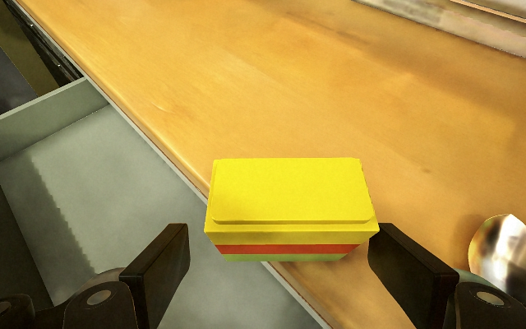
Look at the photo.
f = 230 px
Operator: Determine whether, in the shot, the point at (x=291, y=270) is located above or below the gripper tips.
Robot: In the shot, the point at (x=291, y=270) is below the gripper tips.
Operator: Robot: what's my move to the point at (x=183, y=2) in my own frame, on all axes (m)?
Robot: Should be 0.12 m left, 0.21 m up and 0.24 m forward.
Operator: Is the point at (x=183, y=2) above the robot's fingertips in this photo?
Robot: Yes.
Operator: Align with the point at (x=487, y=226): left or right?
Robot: Looks like right.
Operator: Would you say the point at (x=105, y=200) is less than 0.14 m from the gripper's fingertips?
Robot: No
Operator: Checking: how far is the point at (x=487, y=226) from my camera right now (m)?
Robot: The point at (x=487, y=226) sits about 0.13 m away.
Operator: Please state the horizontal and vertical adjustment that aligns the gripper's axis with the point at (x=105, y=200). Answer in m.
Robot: Aligning the claw with the point at (x=105, y=200) in gripper coordinates takes 0.23 m left and 0.06 m down.
